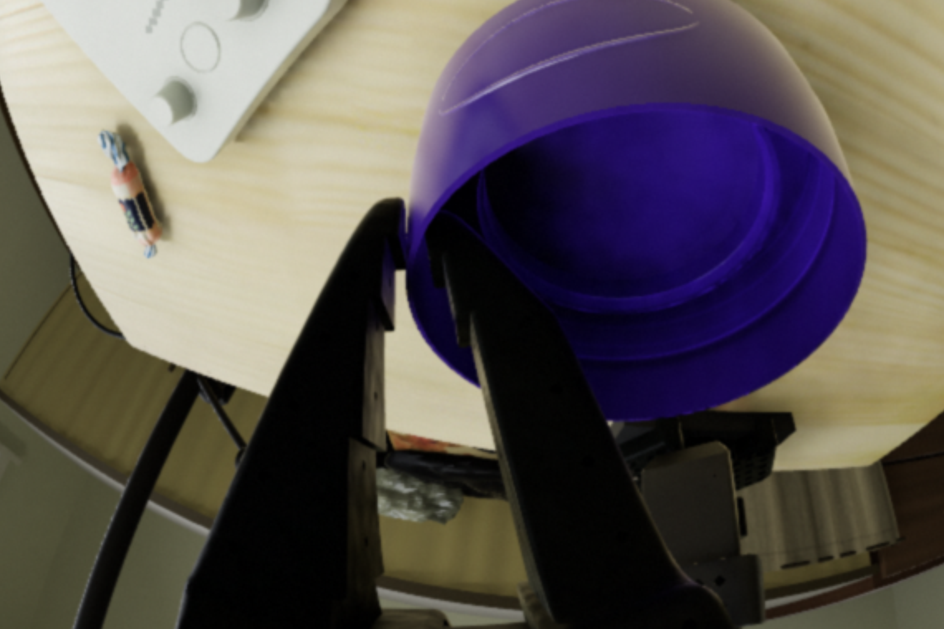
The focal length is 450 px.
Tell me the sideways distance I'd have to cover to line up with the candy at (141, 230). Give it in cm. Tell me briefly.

My estimate is 14 cm left.

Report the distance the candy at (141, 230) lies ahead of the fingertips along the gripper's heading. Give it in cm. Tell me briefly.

Close to 5 cm.

